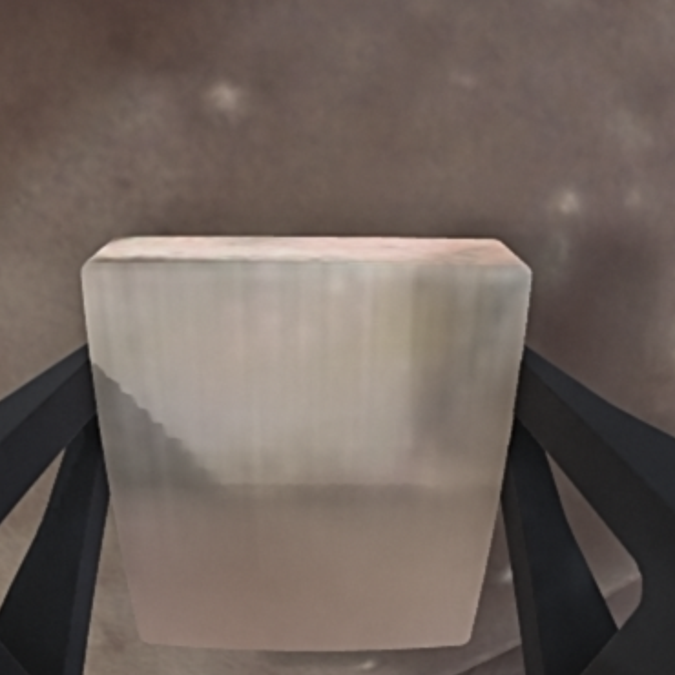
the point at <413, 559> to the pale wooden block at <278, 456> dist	0.03m.
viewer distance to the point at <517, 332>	0.10m.
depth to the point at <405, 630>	0.13m.
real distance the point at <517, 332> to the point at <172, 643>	0.09m.
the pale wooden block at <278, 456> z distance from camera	0.11m.
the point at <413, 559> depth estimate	0.12m.
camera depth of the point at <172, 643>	0.13m.
